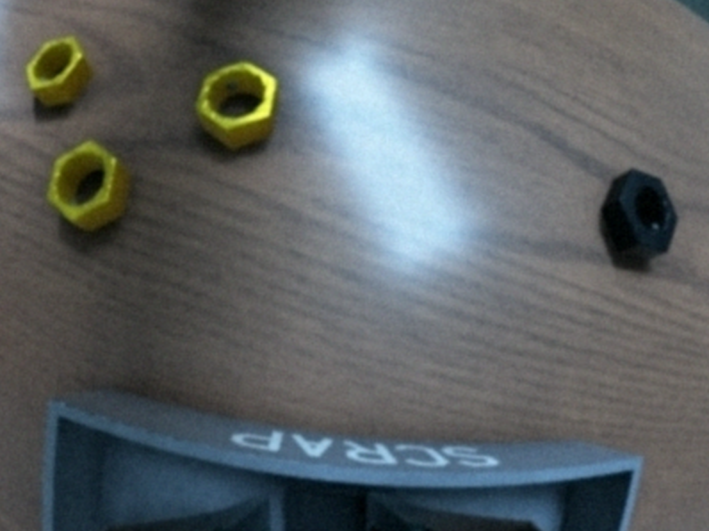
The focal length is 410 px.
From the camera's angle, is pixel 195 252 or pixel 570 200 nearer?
pixel 195 252

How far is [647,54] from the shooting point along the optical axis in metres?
0.20

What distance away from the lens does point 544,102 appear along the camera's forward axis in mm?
181

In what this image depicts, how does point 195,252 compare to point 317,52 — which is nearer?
point 195,252

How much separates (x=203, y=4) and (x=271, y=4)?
0.04 m

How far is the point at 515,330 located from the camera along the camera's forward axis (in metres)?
0.16

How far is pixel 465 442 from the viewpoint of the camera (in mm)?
146

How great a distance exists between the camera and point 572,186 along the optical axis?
0.17 m

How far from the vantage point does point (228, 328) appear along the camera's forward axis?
144 millimetres

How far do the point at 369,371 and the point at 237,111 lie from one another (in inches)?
4.62

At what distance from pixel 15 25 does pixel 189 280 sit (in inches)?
8.00

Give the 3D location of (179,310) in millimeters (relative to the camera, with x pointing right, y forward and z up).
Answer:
(-64, 143, -18)

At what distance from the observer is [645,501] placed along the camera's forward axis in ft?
0.49

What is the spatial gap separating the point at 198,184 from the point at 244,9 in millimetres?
97

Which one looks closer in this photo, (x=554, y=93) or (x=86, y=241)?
(x=86, y=241)

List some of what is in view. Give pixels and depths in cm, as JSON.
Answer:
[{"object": "hexagonal nut", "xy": [241, 81], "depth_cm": 15.2}]

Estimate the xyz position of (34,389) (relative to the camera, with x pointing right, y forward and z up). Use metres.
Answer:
(-0.128, 0.128, -0.055)

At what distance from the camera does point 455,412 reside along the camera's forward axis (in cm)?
14.8
